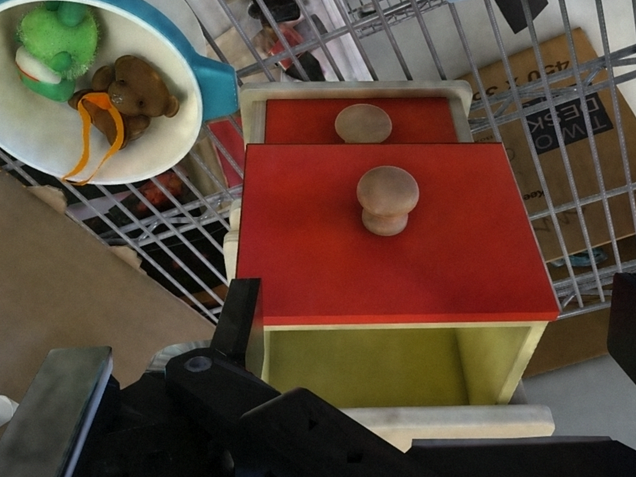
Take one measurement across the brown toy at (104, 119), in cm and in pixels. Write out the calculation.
True span ≈ 4.3 cm
Edges: (81, 89), (125, 147)
Apparent span = √((125 − 81)² + (147 − 89)²) = 73 px
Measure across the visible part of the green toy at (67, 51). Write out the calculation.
True span ≈ 4.7 cm
Edges: (16, 51), (98, 51)
Apparent span = 98 − 16 = 82 px
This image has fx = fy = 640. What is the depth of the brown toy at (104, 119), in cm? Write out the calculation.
Depth = focal length × true span ÷ apparent span = 640 × 4.3 ÷ 73 = 37.7 cm
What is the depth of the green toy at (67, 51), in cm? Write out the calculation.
Depth = focal length × true span ÷ apparent span = 640 × 4.7 ÷ 82 = 36.7 cm
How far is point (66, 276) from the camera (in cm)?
49.2
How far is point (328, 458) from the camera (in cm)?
8.1
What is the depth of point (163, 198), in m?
0.95
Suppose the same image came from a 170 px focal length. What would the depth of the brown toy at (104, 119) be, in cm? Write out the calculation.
Depth = focal length × true span ÷ apparent span = 170 × 4.3 ÷ 73 = 10.0 cm
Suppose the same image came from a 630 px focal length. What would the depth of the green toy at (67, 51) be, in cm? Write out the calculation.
Depth = focal length × true span ÷ apparent span = 630 × 4.7 ÷ 82 = 36.1 cm
